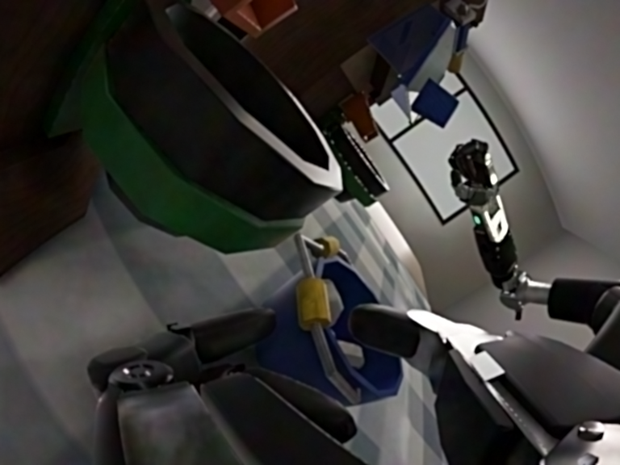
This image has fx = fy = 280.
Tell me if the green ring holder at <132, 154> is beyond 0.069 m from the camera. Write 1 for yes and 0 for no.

0

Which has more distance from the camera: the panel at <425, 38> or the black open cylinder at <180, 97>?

That would be the panel.

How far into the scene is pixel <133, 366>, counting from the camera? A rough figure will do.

Roughly 4 cm.

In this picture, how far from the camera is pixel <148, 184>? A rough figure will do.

Approximately 4 cm.

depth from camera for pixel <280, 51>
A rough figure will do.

About 15 cm from the camera.

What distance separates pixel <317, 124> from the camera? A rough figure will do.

It's 21 cm away.

